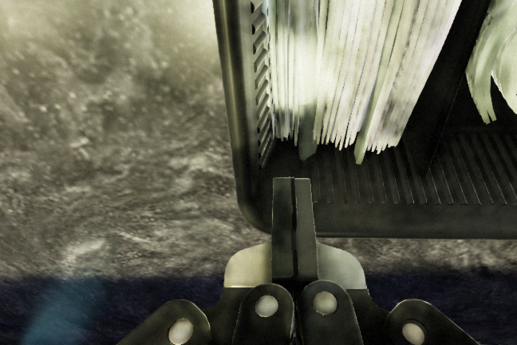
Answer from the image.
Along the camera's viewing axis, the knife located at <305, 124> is 162 mm out.
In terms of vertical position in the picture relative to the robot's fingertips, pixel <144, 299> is further down.
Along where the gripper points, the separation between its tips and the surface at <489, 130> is 90 mm.
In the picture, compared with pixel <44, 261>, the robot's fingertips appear higher.
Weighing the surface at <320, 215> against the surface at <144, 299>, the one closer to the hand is the surface at <320, 215>.
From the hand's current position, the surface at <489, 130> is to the right.
